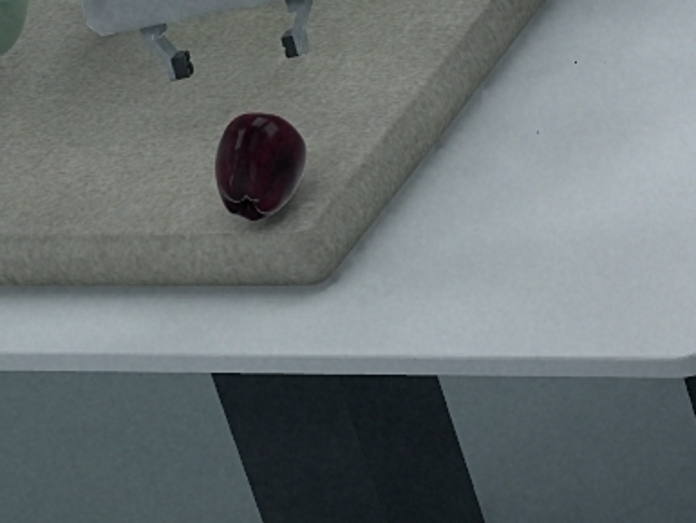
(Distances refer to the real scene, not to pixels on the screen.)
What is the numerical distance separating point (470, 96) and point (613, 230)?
27.0 cm

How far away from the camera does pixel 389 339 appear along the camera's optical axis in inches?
136.60

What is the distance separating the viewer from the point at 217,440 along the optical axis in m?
4.88

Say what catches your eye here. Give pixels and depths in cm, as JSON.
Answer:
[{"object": "red apple", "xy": [248, 181], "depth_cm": 353.5}]

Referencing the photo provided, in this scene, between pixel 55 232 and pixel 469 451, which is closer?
pixel 55 232

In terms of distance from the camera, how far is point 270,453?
447.6 centimetres

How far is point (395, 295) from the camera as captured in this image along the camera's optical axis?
11.554ft

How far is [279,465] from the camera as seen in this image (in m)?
4.48

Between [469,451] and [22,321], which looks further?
[469,451]

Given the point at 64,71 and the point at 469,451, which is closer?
the point at 64,71

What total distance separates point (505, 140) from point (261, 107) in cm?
19.2

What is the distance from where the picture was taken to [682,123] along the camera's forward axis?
3622 mm

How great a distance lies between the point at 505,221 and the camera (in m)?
3.57

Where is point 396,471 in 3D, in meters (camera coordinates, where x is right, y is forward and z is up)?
(0.045, 4.464, -0.192)

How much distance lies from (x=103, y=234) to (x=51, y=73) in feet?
0.95

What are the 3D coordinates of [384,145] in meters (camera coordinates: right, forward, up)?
(0.027, 3.634, 0.086)

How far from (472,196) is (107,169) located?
29.0 centimetres

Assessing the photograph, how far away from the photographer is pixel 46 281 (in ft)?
12.04
